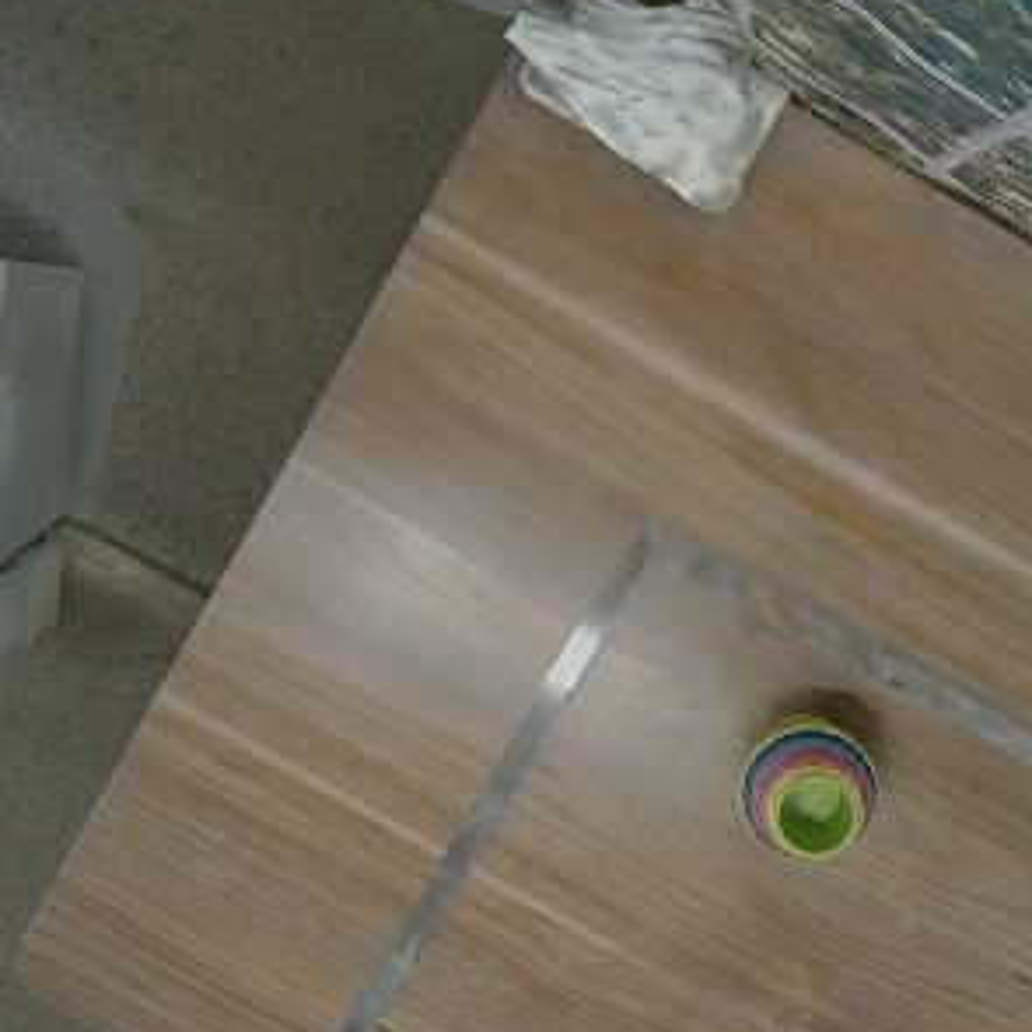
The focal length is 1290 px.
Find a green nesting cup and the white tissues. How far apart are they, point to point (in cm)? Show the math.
Green nesting cup: pixel (813, 809), depth ≈ 77.3 cm
White tissues: pixel (669, 120), depth ≈ 70.8 cm
Gap across the image ≈ 40.6 cm
Depth gap = 77.3 - 70.8 = 6.5 cm
Total distance = sqrt(gap across the image^2 + depth gap^2) = sqrt(40.6^2 + 6.5^2) = 41.1 cm
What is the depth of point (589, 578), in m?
0.807
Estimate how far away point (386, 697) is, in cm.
81.6
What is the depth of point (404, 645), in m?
0.812
